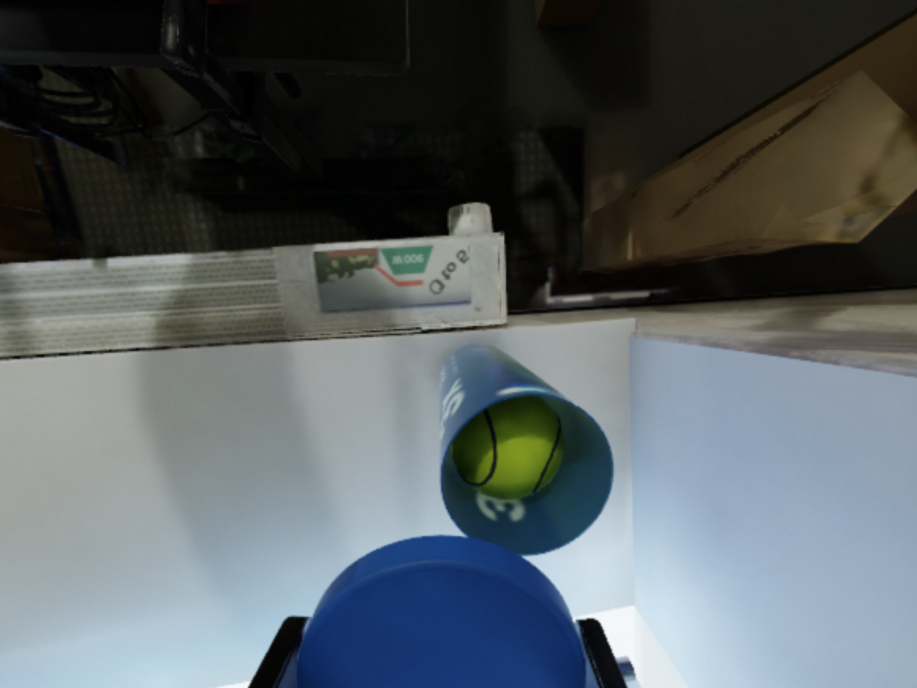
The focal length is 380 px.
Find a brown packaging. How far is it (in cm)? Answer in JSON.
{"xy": [845, 163], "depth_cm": 39.2}
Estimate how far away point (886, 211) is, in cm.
40.0
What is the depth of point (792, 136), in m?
0.424
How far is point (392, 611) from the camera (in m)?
0.096
